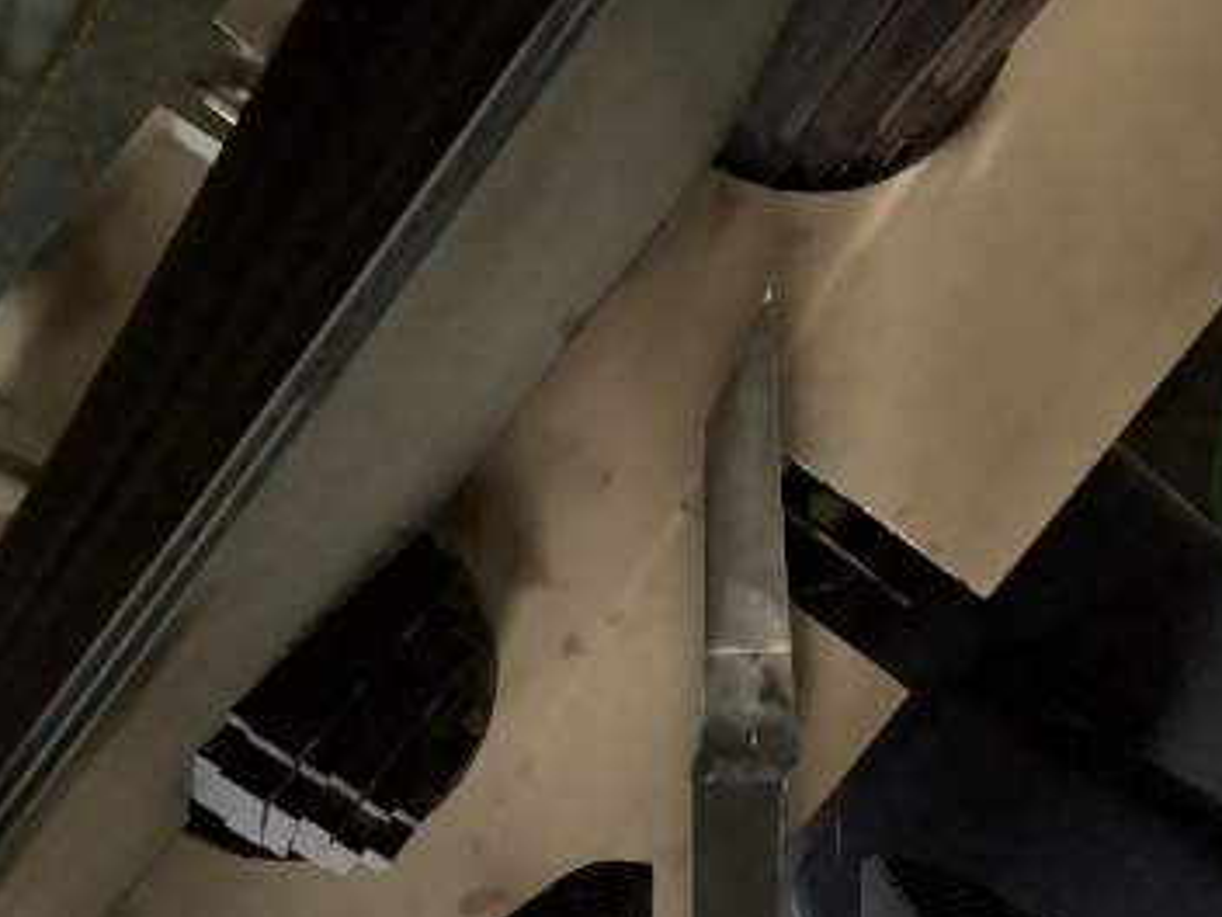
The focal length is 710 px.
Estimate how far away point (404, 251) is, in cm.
8.3
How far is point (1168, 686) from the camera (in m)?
0.40
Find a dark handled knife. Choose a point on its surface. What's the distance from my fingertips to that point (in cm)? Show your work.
Where the fingertips would meet: pixel (755, 905), depth ≈ 14.8 cm
Dark handled knife: pixel (741, 494), depth ≈ 15.9 cm
Forward = object depth - fingertip depth = 15.9 - 14.8 = 1.1 cm
Right of the fingertips ≈ -0.2 cm
Down from the fingertips ≈ -8.6 cm
Distance = √(forward² + right² + down²) = √(1.1² + (-0.2)² + (-8.6)²) = 8.7 cm
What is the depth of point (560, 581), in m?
0.17
